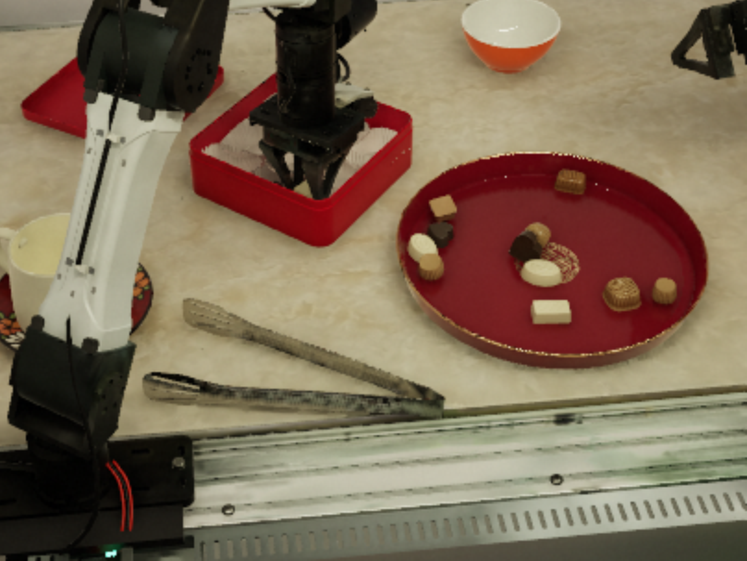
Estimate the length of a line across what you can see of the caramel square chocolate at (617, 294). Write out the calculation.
Real span ≈ 3.4 cm
Edge pixels: (602, 294), (639, 294)
Span in the image = 639 − 602 = 37 px
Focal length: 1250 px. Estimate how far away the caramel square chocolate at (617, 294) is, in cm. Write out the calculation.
Distance = focal length × real span / span in the image = 1250 × 3.4 / 37 = 114.9 cm
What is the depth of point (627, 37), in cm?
156.3
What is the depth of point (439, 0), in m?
1.65
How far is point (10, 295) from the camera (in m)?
1.23
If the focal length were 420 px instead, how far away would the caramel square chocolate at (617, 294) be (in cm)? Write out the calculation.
Distance = focal length × real span / span in the image = 420 × 3.4 / 37 = 38.6 cm
